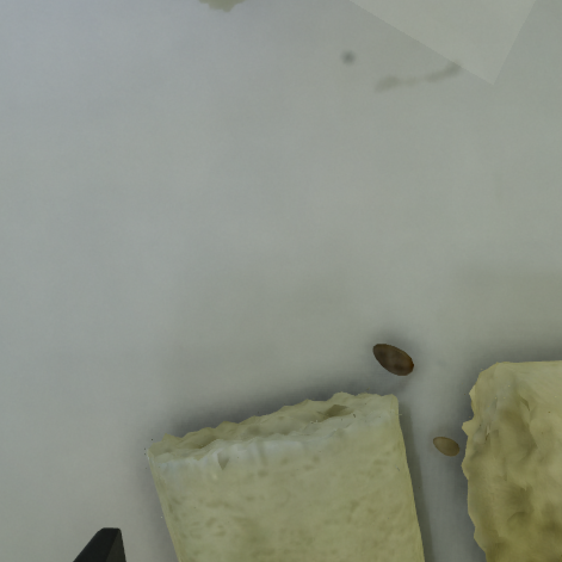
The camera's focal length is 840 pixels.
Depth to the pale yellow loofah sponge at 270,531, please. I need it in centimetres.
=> 19.6 cm
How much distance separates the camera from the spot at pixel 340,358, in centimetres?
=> 23.7 cm
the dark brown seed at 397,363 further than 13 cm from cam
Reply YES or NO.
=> YES
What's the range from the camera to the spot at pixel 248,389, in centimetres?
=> 23.8 cm
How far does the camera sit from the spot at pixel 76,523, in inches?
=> 9.5 in
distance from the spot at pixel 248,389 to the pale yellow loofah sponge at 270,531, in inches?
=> 2.0 in
